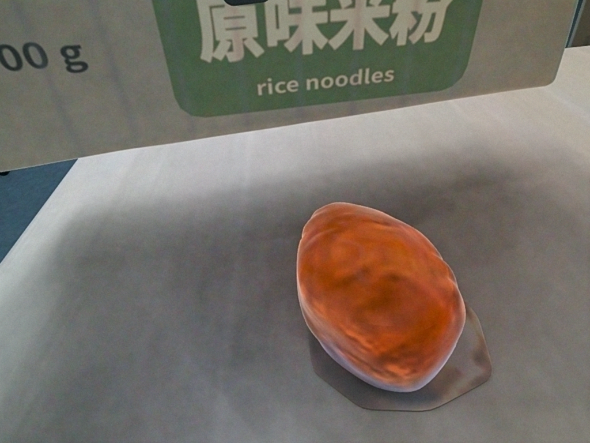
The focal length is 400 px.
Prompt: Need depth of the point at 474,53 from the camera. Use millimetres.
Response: 204

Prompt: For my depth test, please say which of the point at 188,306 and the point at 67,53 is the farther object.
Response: point at 188,306

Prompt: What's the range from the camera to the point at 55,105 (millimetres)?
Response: 182

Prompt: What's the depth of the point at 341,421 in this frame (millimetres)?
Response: 156

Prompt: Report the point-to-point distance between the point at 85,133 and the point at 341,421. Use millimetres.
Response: 174

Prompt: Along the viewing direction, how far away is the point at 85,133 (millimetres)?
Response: 192

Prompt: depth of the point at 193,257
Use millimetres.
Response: 238

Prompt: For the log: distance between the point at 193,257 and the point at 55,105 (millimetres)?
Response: 105

